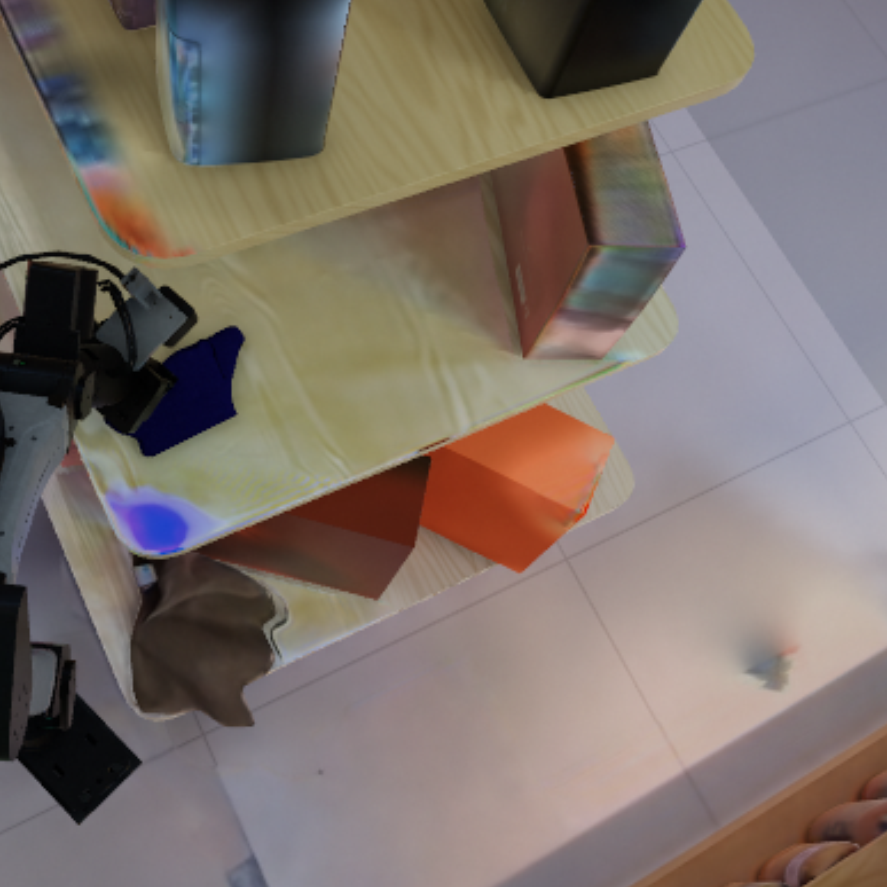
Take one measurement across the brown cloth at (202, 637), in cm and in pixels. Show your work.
Real size ≈ 19.6 cm
Edge pixels: (201, 710), (205, 554)
Size in the image = √((205 − 201)² + (710 − 554)²) = 156 px
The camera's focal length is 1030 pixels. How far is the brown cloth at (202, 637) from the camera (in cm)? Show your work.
Depth = focal length × real size ÷ size in the image = 1030 × 19.6 ÷ 156 = 129.4 cm
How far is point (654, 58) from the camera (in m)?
0.83
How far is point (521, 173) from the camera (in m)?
1.13
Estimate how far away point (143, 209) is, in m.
0.72
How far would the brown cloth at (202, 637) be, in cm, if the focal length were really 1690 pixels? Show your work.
Depth = focal length × real size ÷ size in the image = 1690 × 19.6 ÷ 156 = 212.3 cm
